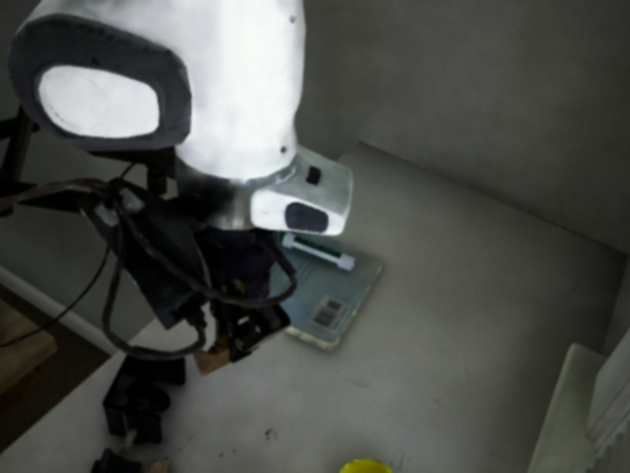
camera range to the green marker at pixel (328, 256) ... 73.9 centimeters
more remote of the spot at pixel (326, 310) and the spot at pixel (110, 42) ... the spot at pixel (326, 310)
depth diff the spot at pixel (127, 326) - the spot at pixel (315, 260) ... 102.1 centimeters
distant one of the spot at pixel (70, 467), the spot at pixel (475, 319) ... the spot at pixel (475, 319)
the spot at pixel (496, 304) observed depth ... 75.2 centimeters
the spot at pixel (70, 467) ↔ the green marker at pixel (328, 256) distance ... 35.9 centimeters
